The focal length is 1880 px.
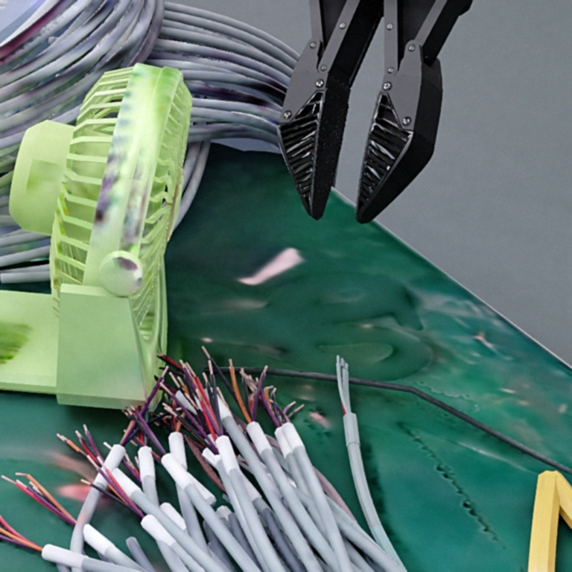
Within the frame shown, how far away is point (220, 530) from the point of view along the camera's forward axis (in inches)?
36.16

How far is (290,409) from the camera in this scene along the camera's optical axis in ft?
3.461

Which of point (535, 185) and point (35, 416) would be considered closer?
point (35, 416)

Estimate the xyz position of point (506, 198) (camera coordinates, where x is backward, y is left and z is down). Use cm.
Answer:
(-289.2, -33.9, -13.5)

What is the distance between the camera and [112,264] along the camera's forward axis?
0.949 meters

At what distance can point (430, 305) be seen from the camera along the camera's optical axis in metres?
1.160

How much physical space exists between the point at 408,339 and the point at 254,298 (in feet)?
0.322

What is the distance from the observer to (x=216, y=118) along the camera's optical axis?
121.5 centimetres

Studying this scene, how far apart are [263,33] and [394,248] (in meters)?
0.180

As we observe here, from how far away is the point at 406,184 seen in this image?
100.0 centimetres

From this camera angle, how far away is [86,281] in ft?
3.169

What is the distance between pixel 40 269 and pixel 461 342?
257mm

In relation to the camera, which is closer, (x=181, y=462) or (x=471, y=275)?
(x=181, y=462)

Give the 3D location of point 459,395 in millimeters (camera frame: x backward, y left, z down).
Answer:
(-1082, -100, 63)

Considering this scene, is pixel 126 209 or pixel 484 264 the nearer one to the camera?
pixel 126 209

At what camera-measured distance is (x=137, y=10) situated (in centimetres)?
114.8

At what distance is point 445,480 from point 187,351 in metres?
0.176
